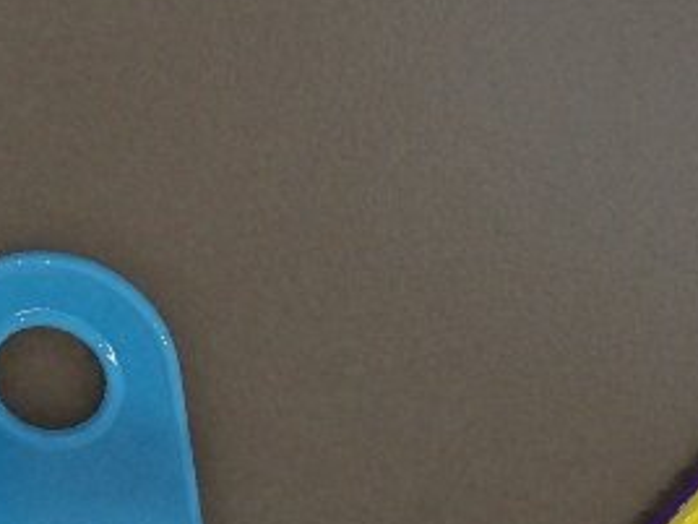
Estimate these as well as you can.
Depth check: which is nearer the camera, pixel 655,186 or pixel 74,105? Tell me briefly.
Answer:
The closer one is pixel 74,105.
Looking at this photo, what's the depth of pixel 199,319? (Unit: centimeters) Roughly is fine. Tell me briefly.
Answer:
Pixel 199,319 sits about 14 cm away.
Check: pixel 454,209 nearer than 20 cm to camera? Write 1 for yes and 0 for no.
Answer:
1
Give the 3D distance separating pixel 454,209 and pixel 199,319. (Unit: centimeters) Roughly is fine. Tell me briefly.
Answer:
Roughly 5 cm in a straight line.
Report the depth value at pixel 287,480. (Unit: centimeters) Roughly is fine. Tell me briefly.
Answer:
Pixel 287,480 sits about 16 cm away.
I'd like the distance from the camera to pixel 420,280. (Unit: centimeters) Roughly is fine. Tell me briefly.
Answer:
About 15 cm.
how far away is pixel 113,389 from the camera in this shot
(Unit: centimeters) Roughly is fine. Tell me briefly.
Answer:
14 cm or so.
